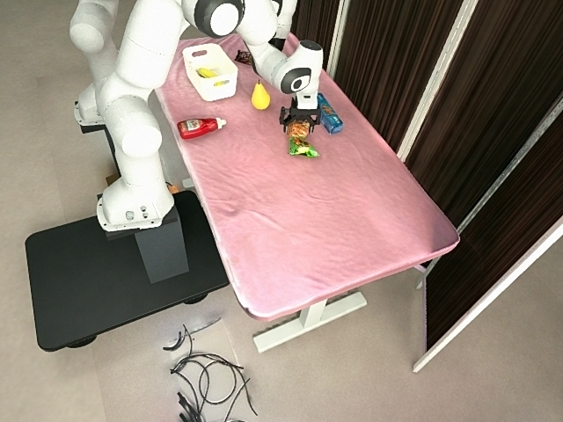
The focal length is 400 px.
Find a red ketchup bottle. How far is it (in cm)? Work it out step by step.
Pixel: (193, 130)
Edges: (178, 131), (218, 123)
Apparent size = √((218 − 178)² + (131 − 123)²) = 41 px
Actual size ≈ 14.5 cm
Depth = focal length × actual size / apparent size = 400 × 14.5 / 41 = 141.5 cm
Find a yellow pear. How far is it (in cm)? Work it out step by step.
Pixel: (258, 97)
Edges: (254, 89), (266, 108)
Apparent size = √((266 − 254)² + (108 − 89)²) = 22 px
Actual size ≈ 8.5 cm
Depth = focal length × actual size / apparent size = 400 × 8.5 / 22 = 154.5 cm
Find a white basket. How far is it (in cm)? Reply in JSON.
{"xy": [220, 65], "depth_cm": 172.7}
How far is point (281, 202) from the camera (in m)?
1.312
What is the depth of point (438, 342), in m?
1.520
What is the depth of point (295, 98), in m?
1.304
